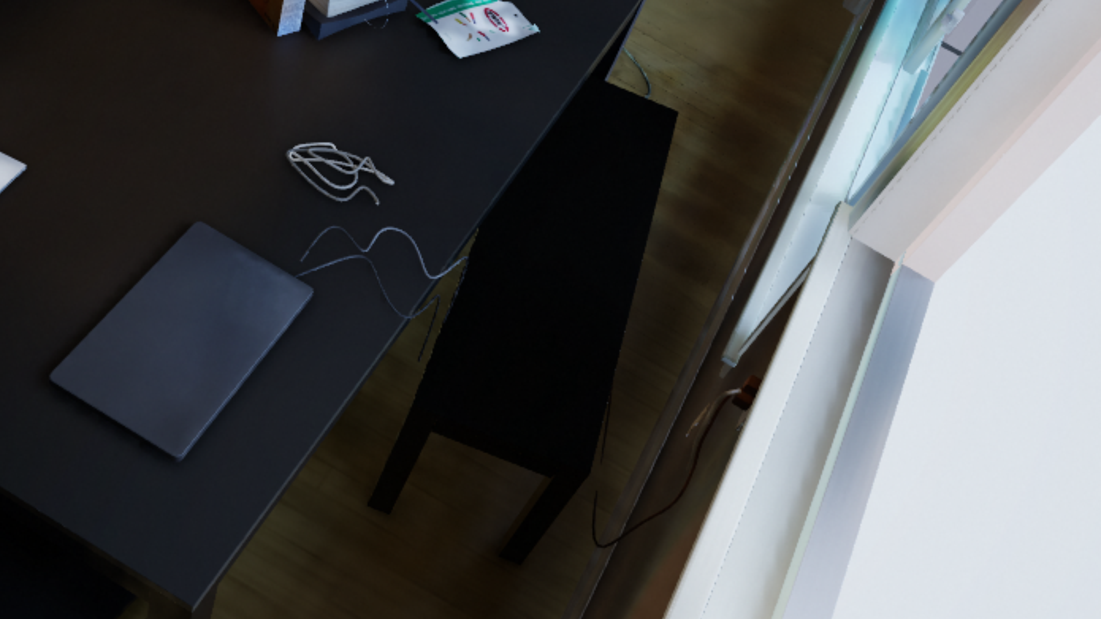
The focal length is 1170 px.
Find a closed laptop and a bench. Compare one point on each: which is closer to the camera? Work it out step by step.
Closed laptop: at (190, 323), depth ≈ 173.4 cm
Bench: at (548, 404), depth ≈ 222.3 cm
Comparison: 173.4 < 222.3
Closer to the camera: closed laptop
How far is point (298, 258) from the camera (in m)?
1.880
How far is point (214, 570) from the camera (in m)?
1.544
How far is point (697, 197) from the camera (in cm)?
332.3
